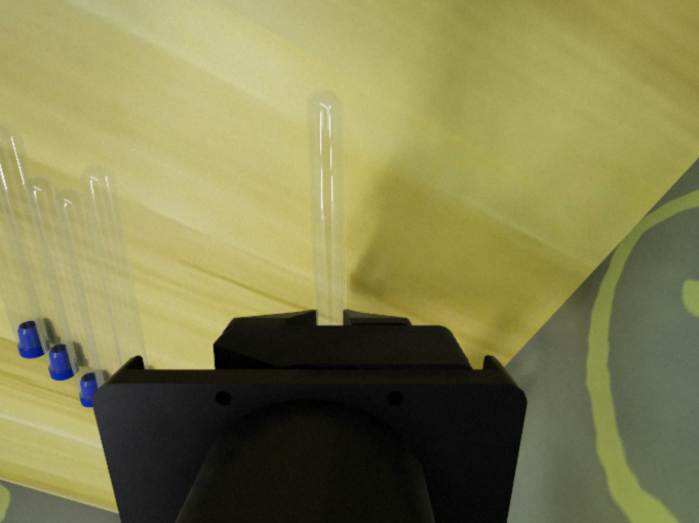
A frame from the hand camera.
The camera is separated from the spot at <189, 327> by 238 mm.
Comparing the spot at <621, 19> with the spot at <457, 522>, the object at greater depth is the spot at <621, 19>.
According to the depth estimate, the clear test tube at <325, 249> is 156 mm from the camera.
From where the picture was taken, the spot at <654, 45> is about 160 mm away.
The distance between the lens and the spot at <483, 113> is 174 mm.
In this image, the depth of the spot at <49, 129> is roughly 184 mm.
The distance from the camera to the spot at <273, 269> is 216 mm.
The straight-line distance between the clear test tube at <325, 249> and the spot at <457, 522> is 104 mm.
